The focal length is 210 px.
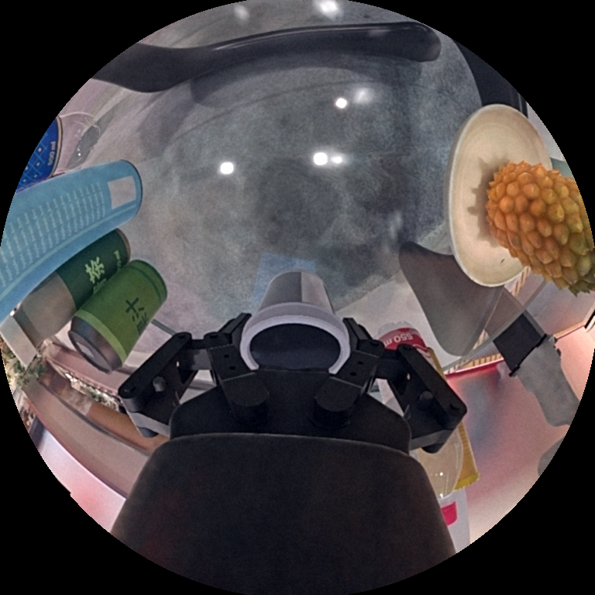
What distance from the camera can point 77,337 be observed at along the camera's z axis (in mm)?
104

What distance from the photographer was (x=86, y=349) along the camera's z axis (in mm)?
110

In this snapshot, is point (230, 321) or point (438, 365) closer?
point (230, 321)

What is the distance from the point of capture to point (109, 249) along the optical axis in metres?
0.14

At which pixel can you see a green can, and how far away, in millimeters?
[133, 305], 147 millimeters

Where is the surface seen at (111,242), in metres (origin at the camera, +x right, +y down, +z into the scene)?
(-0.187, -0.056, 0.144)

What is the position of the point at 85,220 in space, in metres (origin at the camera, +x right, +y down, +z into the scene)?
(-0.150, -0.055, 0.084)

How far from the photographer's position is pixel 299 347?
0.13m

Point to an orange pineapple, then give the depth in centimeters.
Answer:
(518,232), 9.2 centimeters

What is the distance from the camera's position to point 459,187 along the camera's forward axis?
0.13 m

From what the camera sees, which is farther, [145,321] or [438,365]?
[438,365]

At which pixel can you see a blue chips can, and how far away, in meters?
(117, 192), 0.109 meters

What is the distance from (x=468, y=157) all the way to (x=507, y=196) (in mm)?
48

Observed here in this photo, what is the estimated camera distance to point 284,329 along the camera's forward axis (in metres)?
0.12

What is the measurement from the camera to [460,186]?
12.6 cm

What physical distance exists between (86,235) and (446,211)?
281 millimetres

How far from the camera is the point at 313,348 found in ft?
0.41

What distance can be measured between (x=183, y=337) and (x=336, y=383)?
0.08 meters

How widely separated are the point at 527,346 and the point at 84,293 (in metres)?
0.86
